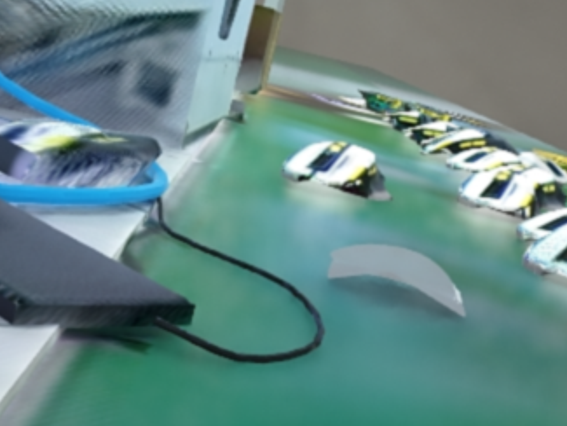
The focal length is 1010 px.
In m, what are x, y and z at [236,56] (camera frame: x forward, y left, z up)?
(1.037, 0.049, 0.160)

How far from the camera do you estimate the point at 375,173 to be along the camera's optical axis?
841mm

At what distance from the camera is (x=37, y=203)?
47.4cm

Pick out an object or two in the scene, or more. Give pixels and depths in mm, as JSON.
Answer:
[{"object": "flat black box", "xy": [82, 285], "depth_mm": 345}, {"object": "blue hose", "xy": [32, 198], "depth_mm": 469}, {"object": "black cord", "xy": [316, 343], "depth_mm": 385}]

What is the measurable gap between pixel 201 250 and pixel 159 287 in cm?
13.2

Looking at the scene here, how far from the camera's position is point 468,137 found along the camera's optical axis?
4.261 ft

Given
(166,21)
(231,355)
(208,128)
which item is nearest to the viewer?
(231,355)

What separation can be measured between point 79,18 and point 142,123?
93 millimetres

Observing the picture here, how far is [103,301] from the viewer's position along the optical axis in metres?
0.34

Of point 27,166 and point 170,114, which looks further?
point 170,114

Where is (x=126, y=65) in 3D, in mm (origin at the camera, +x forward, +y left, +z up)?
(778, 122, 114)

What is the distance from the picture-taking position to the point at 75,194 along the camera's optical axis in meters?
0.49

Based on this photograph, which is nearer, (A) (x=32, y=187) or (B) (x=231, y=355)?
(B) (x=231, y=355)

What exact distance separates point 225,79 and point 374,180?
0.23 m

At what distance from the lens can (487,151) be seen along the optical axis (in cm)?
121.1

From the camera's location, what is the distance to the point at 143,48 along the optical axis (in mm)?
776

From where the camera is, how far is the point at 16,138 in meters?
0.54
